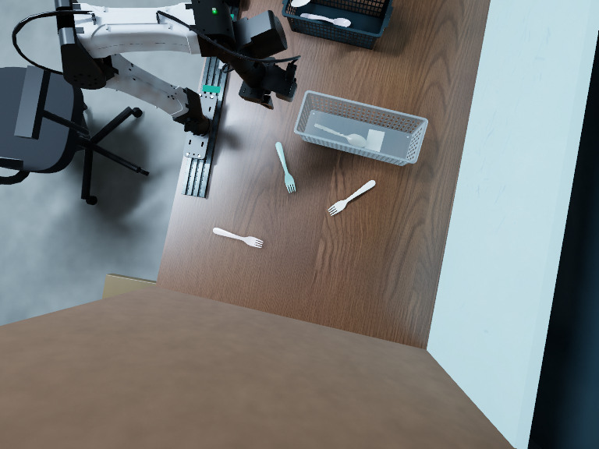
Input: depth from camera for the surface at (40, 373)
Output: 38.3 cm
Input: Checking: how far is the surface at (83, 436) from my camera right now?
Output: 29.8 cm
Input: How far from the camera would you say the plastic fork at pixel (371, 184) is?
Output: 84.7 cm
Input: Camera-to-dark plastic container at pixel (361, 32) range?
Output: 79.9 cm
